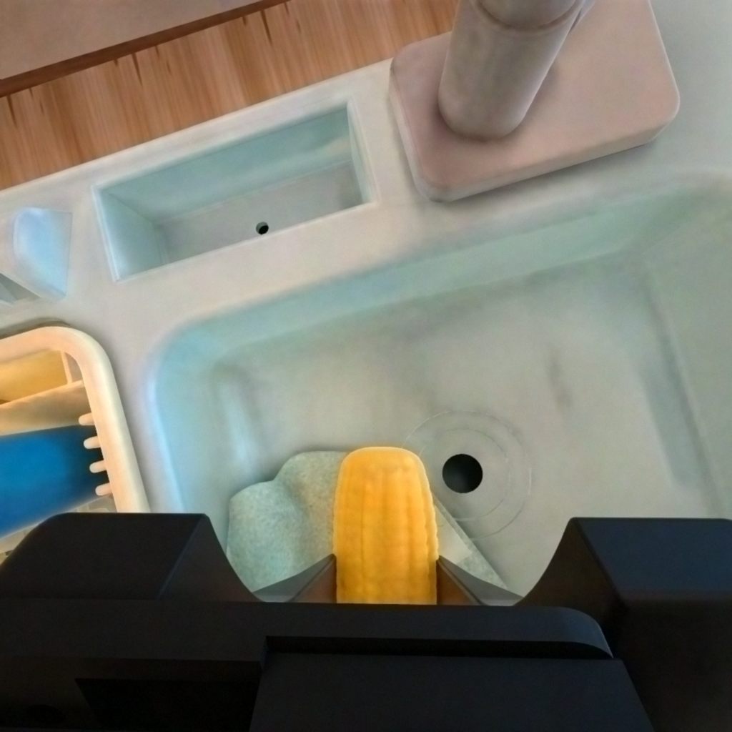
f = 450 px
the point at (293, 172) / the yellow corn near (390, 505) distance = 140 millimetres
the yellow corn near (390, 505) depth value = 137 millimetres
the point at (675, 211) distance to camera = 165 millimetres
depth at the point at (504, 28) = 99 millimetres
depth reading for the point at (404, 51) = 144 millimetres
